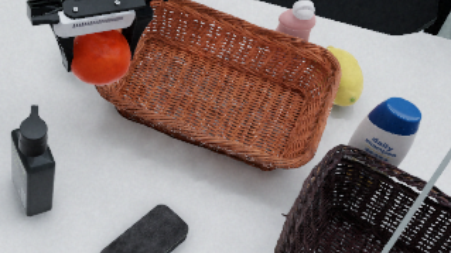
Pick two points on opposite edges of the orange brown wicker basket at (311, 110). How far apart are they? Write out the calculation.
Physical size ≈ 18.5 cm
Opposite edges: (196, 145), (241, 19)
Size in pixels = √((241 − 196)² + (145 − 19)²) = 134 px
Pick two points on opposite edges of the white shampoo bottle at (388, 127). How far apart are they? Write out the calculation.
Physical size ≈ 6.0 cm
Opposite edges: (364, 116), (414, 140)
Size in pixels = √((414 − 364)² + (140 − 116)²) = 55 px
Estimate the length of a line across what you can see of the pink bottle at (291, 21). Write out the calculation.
Physical size ≈ 4.7 cm
Opposite edges: (278, 17), (312, 28)
Size in pixels = √((312 − 278)² + (28 − 17)²) = 36 px
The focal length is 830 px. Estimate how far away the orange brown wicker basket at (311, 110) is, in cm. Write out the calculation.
Depth = focal length × physical size / size in pixels = 830 × 18.5 / 134 = 114.6 cm
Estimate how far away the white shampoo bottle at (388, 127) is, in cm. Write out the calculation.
Depth = focal length × physical size / size in pixels = 830 × 6.0 / 55 = 90.5 cm
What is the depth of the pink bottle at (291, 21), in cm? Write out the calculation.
Depth = focal length × physical size / size in pixels = 830 × 4.7 / 36 = 108.4 cm
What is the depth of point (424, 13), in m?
1.296
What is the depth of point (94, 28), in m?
0.868
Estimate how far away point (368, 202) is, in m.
0.989
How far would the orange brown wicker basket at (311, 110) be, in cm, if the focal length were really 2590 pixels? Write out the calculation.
Depth = focal length × physical size / size in pixels = 2590 × 18.5 / 134 = 357.6 cm
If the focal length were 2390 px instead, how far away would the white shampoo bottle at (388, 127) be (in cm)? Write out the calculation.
Depth = focal length × physical size / size in pixels = 2390 × 6.0 / 55 = 260.7 cm
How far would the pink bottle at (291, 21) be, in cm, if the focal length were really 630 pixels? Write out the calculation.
Depth = focal length × physical size / size in pixels = 630 × 4.7 / 36 = 82.2 cm
